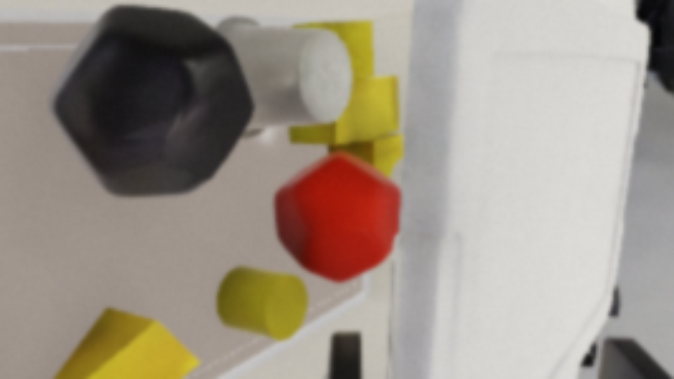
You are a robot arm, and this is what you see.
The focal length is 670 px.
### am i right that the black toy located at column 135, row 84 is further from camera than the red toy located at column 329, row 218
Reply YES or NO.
NO

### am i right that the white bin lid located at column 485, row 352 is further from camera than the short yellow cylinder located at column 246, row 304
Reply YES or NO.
NO

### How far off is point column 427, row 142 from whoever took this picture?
0.173 meters

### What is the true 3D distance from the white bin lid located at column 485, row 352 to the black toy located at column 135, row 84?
0.145 meters

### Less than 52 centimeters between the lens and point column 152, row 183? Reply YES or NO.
YES

